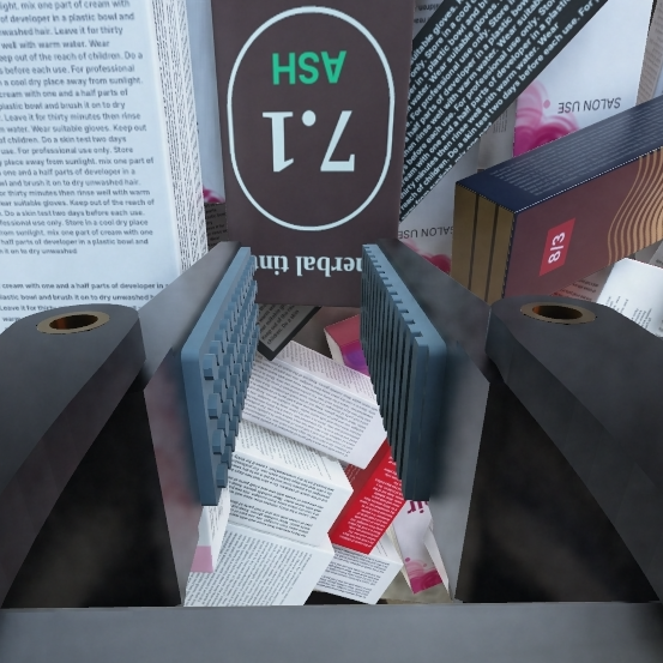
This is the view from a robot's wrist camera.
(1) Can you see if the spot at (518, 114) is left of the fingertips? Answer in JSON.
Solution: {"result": false}
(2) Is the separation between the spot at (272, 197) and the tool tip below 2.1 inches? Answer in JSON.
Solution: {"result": true}
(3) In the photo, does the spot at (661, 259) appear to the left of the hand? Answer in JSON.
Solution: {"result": false}
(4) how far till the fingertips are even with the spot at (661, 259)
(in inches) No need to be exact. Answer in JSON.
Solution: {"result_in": 4}
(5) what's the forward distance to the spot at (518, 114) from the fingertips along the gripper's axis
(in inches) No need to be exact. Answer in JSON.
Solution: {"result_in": 3}
